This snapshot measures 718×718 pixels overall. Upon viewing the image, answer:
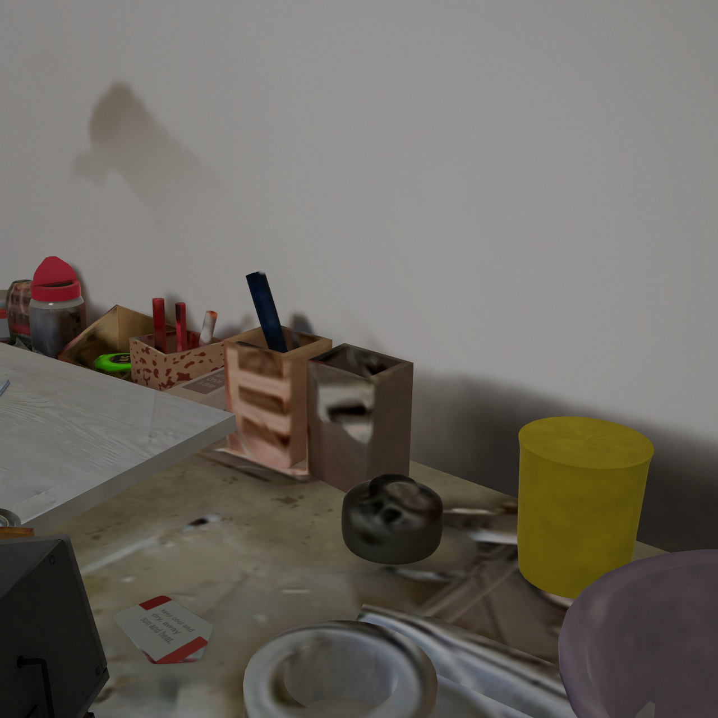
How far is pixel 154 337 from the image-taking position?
3.580 feet

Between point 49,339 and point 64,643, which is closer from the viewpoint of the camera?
point 64,643

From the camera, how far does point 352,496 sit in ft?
2.641

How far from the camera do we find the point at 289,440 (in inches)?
37.62

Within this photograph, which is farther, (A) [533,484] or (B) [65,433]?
(B) [65,433]

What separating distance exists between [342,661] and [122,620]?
0.191 m

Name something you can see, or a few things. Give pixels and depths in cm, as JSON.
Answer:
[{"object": "dark pot", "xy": [386, 519], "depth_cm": 77.0}, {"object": "yellow tub", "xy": [585, 463], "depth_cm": 69.9}, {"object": "brown-grey box", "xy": [377, 414], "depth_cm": 87.6}, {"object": "dark blue bar", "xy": [270, 311], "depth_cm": 100.3}]

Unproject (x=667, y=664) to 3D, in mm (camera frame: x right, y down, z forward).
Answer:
(207, 205, 609)

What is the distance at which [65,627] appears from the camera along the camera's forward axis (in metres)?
0.433

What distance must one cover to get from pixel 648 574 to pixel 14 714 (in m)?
0.405

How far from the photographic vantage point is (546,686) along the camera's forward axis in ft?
1.986

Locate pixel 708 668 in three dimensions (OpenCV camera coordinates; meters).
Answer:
(0.238, 0.211, 0.618)

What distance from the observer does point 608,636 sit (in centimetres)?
57.0

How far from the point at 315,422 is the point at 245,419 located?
9.8 cm

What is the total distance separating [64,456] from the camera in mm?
845

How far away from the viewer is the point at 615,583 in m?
0.594

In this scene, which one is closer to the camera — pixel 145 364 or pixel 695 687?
pixel 695 687

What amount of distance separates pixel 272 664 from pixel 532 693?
0.566 ft
